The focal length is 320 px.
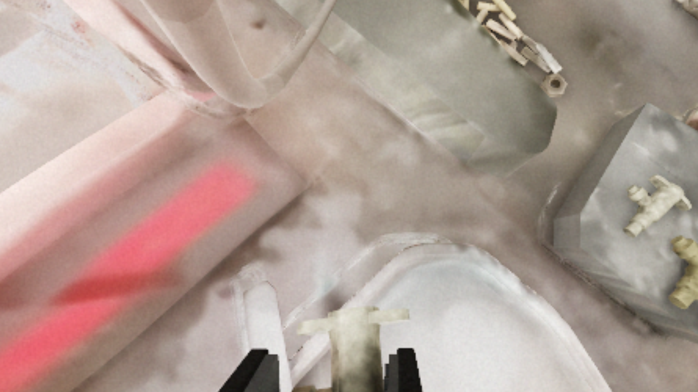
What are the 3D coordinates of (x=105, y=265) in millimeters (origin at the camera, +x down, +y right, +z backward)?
(36, -126, -199)

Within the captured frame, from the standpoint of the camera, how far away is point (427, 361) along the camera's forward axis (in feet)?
0.698

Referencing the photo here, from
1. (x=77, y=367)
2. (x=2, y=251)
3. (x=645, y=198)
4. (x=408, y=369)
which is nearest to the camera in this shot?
(x=408, y=369)

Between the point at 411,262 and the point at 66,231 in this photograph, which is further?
the point at 411,262

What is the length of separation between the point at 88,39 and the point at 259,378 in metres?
0.347

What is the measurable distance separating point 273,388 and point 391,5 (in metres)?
0.256

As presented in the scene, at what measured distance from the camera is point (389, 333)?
0.725 feet

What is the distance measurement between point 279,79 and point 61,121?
9.06 inches

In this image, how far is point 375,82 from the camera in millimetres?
290

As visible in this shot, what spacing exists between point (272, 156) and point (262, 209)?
70 millimetres

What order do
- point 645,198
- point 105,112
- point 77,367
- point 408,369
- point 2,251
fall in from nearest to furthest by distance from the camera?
1. point 408,369
2. point 2,251
3. point 645,198
4. point 77,367
5. point 105,112

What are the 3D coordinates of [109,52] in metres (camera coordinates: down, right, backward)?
(-0.125, -0.197, -0.297)

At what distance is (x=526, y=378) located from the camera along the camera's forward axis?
200 millimetres

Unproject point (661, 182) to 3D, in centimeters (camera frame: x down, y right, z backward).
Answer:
(-1.0, 23.2, -20.0)

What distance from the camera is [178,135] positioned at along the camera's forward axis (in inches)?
5.79

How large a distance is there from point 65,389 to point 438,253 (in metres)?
0.289

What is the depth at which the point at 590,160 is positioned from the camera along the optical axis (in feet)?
0.830

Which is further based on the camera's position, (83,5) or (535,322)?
(535,322)

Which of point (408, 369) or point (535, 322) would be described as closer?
point (408, 369)

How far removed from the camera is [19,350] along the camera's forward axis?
0.207m

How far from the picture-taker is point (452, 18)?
0.749 feet

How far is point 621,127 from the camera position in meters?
0.233

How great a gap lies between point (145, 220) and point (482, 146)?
21.5 centimetres
